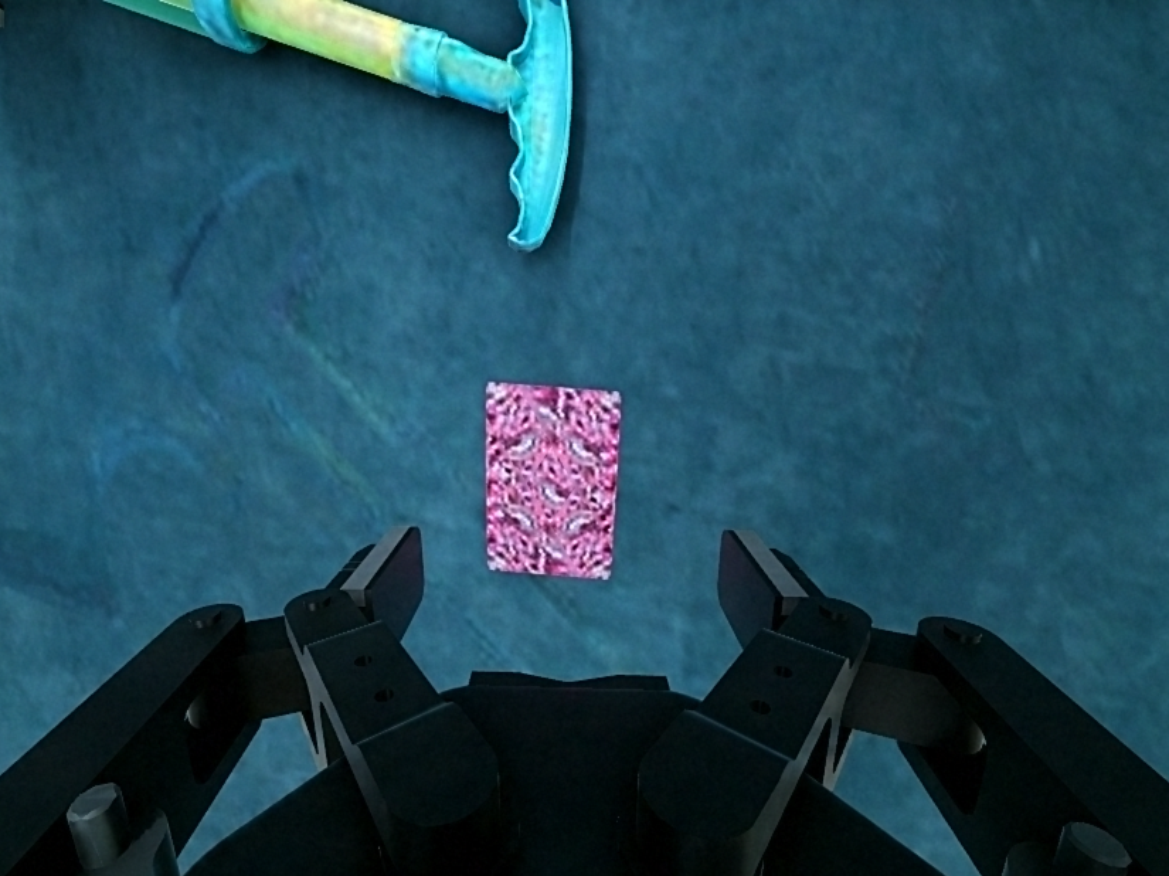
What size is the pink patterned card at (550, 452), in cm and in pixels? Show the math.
True span: about 8.6 cm
Opposite edges: (543, 573), (554, 386)
Span in pixels = sqrt((554 - 543)^2 + (573 - 386)^2) = 187 px
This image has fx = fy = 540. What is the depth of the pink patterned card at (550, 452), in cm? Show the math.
Depth = focal length * true span / span in pixels = 540 * 8.6 / 187 = 24.8 cm
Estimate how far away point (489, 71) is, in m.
0.178
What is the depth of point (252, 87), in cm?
20.2
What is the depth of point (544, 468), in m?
0.235
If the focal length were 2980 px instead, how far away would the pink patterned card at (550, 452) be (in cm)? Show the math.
Depth = focal length * true span / span in pixels = 2980 * 8.6 / 187 = 137.0 cm
